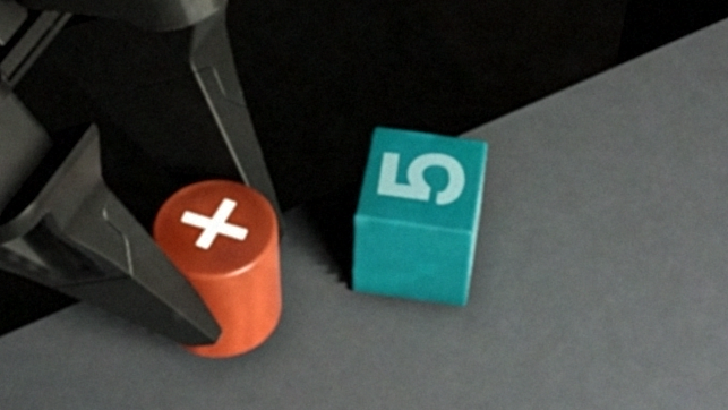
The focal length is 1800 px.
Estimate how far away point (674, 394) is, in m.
0.435
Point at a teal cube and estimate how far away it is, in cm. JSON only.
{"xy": [416, 246], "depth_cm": 43.5}
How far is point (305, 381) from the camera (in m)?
0.436
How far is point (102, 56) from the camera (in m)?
0.421
